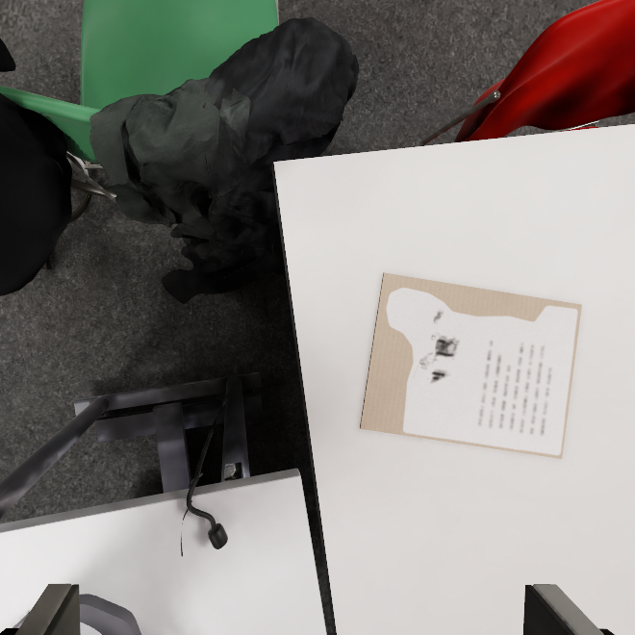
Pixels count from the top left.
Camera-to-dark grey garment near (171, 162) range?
About 38.6 cm.
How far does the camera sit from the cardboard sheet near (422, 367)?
About 51.3 cm.
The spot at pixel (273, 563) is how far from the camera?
About 46.2 cm.
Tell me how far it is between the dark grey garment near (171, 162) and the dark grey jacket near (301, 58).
About 22.0 cm.
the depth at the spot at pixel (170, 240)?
About 108.6 cm.
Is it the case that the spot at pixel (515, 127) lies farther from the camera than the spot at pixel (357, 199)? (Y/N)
Y.
